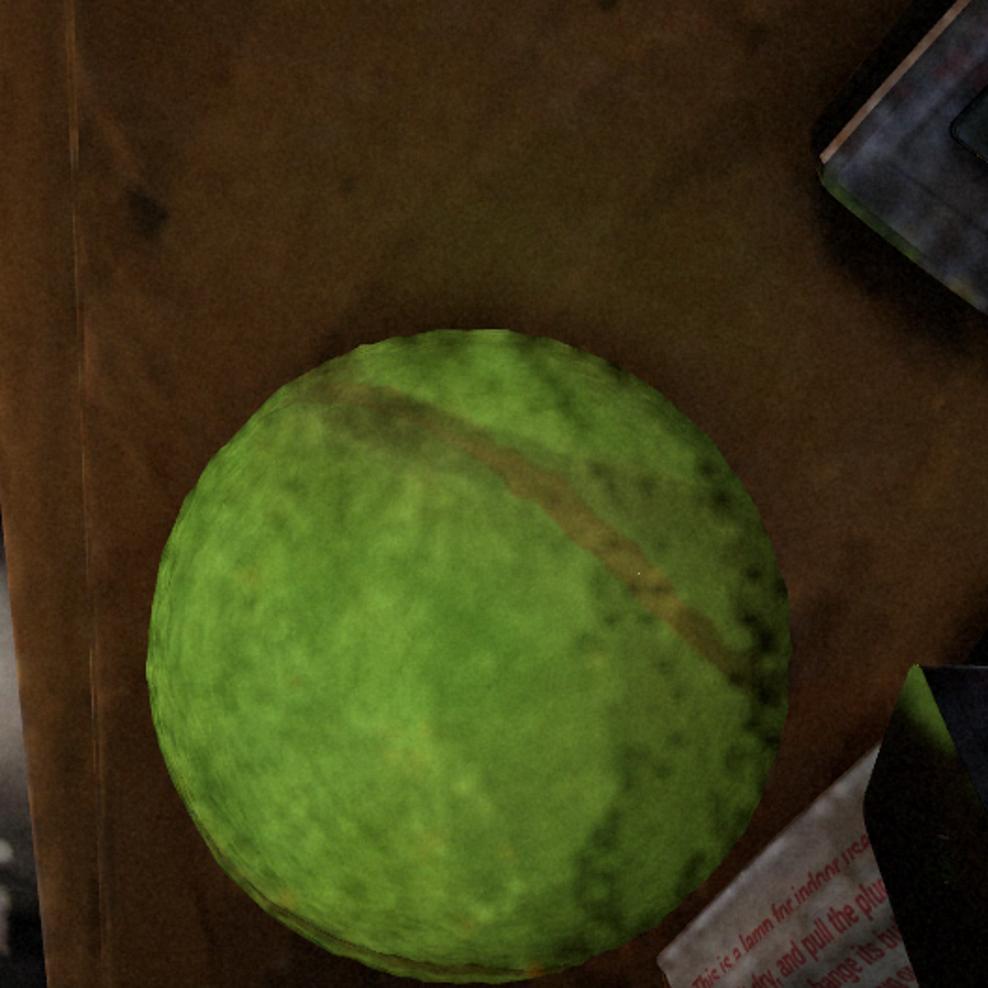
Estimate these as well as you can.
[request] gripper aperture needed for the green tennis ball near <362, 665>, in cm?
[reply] It measures about 5.4 cm.
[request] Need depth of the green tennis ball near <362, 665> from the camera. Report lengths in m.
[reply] The green tennis ball near <362, 665> sits about 0.080 m away.
